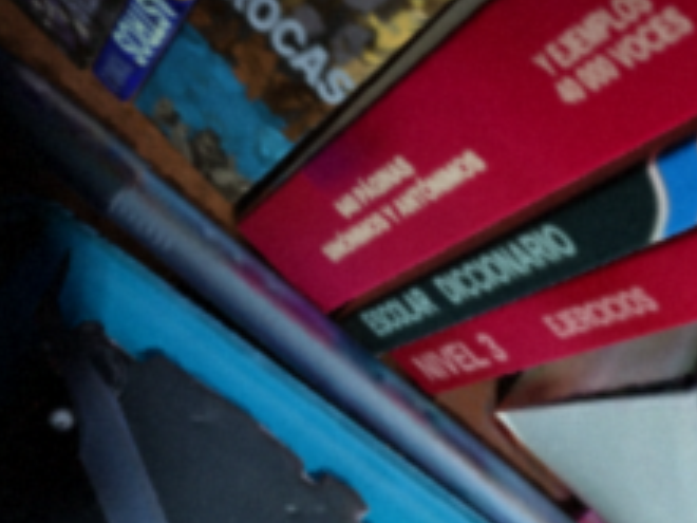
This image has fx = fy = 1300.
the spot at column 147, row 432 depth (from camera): 21.7 cm
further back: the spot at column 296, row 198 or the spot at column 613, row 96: The spot at column 296, row 198
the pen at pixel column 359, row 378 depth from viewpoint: 23.2 cm
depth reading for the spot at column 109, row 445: 20.9 cm
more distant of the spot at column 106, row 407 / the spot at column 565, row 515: The spot at column 565, row 515
